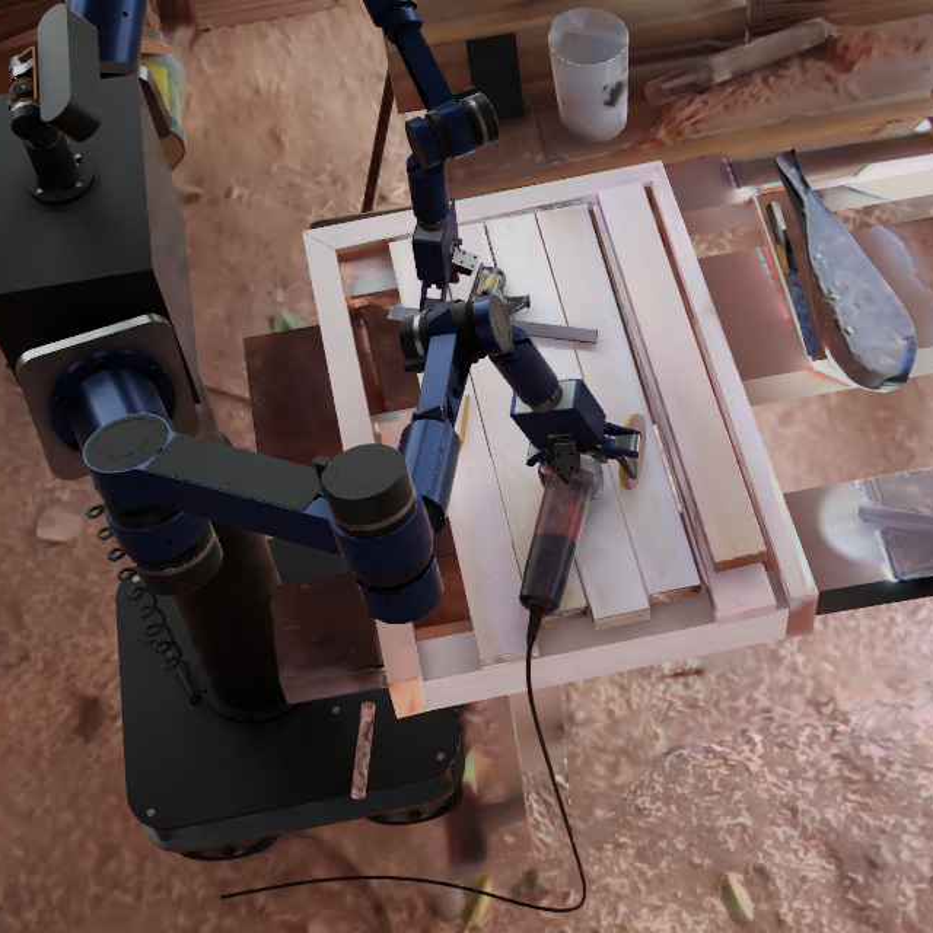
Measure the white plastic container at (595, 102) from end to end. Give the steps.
Physical size: about 21.6 cm
Edges: (587, 7), (587, 141)
Apparent size = 141 - 7 = 134 px
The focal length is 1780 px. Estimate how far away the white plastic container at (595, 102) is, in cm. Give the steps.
Depth = focal length * physical size / apparent size = 1780 * 21.6 / 134 = 286.9 cm
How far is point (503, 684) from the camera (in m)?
2.296
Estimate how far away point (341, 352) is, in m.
2.508
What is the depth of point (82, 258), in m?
1.853
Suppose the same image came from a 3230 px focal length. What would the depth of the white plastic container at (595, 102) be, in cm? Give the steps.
Depth = focal length * physical size / apparent size = 3230 * 21.6 / 134 = 520.7 cm
